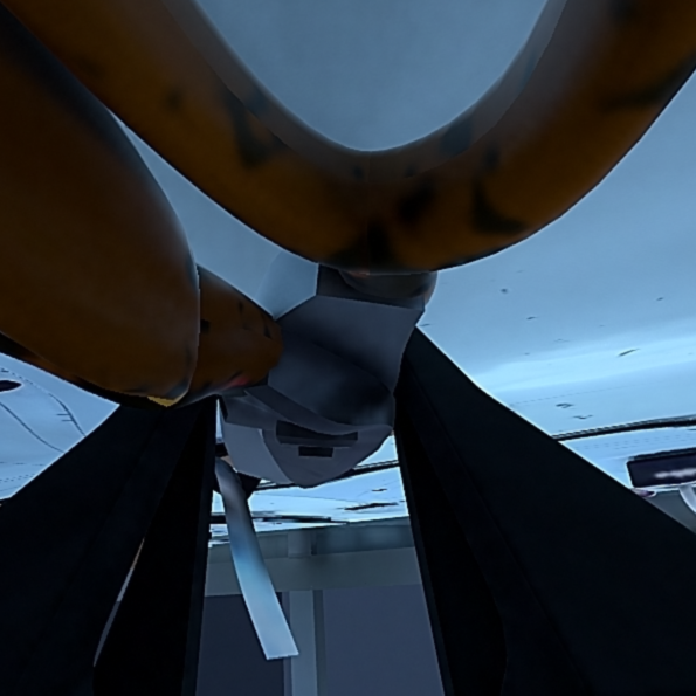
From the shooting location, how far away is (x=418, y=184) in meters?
0.052

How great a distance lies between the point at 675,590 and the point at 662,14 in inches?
1.72

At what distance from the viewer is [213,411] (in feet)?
0.377

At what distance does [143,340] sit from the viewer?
0.152 ft

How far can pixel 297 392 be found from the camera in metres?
0.080

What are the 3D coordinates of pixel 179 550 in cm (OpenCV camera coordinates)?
(-2.5, 2.8, 10.0)

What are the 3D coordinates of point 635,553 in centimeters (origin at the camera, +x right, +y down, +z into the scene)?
(2.3, 1.5, 5.6)

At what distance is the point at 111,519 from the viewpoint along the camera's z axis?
65mm

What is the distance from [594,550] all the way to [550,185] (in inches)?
1.28

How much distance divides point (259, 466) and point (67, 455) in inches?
5.23

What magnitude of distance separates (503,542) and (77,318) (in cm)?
4.1

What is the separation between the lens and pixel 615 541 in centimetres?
5.7

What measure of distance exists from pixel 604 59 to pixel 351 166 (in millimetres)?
29

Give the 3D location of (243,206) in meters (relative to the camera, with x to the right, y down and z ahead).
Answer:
(-0.008, -0.012, 0.047)

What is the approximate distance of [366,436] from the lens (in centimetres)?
12.0

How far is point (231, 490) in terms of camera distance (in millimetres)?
347

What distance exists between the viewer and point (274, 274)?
0.270 ft
